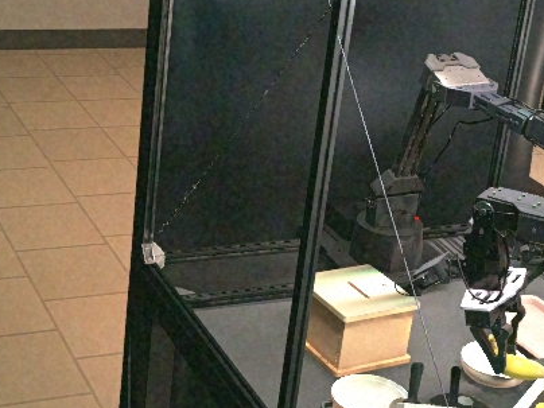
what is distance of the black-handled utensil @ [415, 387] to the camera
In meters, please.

1.58m

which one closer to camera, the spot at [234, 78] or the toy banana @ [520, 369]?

The toy banana @ [520, 369]

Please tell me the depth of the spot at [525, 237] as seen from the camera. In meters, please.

1.46m

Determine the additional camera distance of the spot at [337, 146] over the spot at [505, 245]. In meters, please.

0.83m

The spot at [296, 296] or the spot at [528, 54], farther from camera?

The spot at [528, 54]

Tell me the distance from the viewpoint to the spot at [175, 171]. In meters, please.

2.13m

